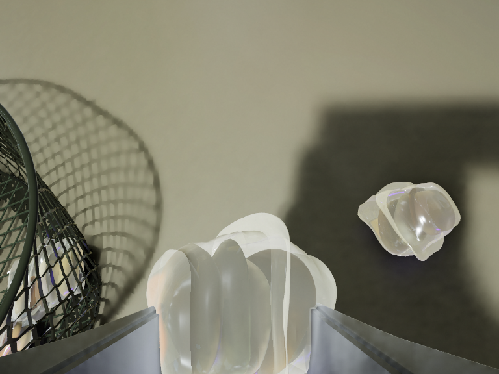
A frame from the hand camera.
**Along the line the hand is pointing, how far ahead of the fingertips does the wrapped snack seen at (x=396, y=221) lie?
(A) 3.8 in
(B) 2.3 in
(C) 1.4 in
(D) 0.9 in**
A

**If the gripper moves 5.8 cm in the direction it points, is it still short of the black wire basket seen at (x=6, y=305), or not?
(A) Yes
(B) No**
B

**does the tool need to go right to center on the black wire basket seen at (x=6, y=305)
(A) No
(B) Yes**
A

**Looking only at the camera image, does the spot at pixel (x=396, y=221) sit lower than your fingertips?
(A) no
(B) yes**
A

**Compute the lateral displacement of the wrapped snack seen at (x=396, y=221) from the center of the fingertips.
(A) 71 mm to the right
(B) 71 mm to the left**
A

